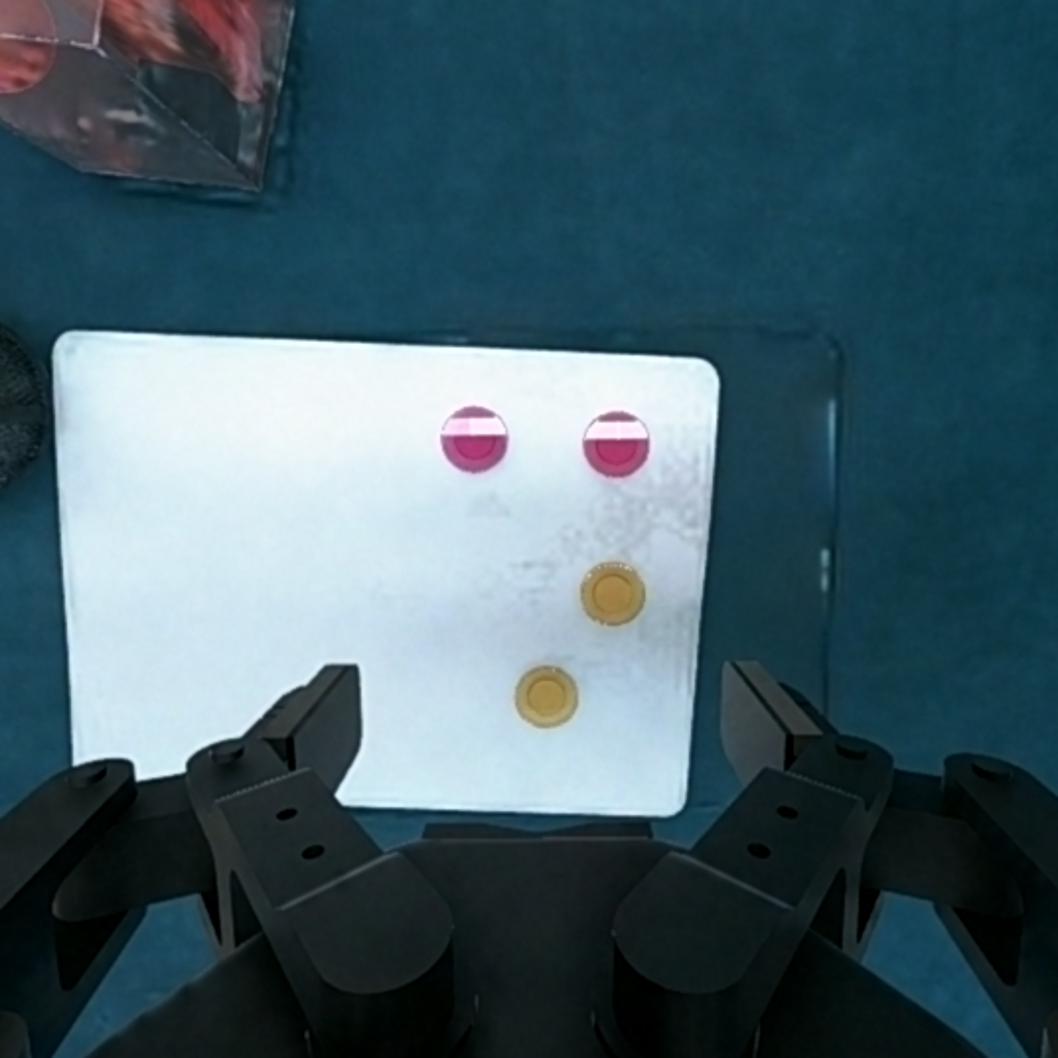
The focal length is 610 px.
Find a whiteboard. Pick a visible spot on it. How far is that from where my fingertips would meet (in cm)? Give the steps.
Where the fingertips would meet: pixel (541, 695), depth ~ 15.0 cm
Whiteboard: pixel (245, 488), depth ~ 28.0 cm
Ahead = object depth - fingertip depth = 28.0 - 15.0 = 13.0 cm
Right of the fingertips ~ -13.6 cm
Down from the fingertips ~ -5.3 cm
Straight-line distance = sqrt(ahead**2 + right**2 + down**2) = sqrt(13.0**2 + (-13.6)**2 + (-5.3)**2) = 19.5 cm
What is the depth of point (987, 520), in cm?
28.7
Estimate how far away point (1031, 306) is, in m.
0.275
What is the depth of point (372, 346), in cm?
27.3
